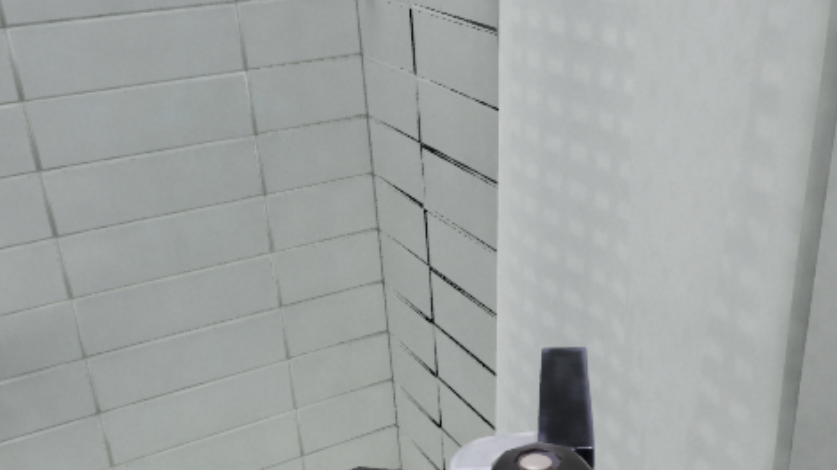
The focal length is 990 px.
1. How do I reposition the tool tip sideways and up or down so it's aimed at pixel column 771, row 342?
0.3 in to the right / 0.2 in up
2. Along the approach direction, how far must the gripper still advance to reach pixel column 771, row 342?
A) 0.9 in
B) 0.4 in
B
